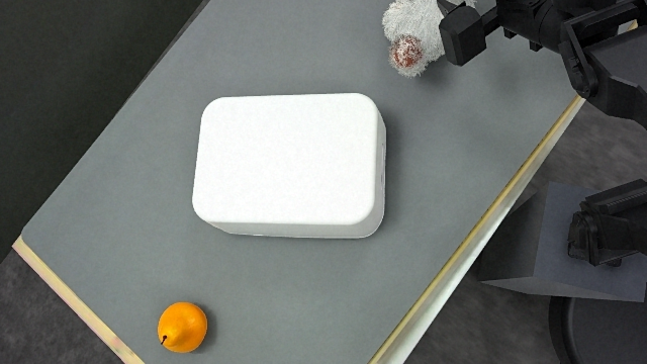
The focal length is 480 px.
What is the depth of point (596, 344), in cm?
112.5
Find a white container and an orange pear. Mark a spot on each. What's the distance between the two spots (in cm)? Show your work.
White container: at (240, 173), depth: about 69.4 cm
Orange pear: at (175, 334), depth: about 66.9 cm
Difference in the image plane: about 24.0 cm
Depth difference = 69.4 - 66.9 = 2.5 cm
Distance = sqrt(difference in the image plane^2 + depth difference^2) = sqrt(24.0^2 + 2.5^2) = 24.1 cm
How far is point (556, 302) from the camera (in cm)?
122.8
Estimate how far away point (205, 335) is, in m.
0.75
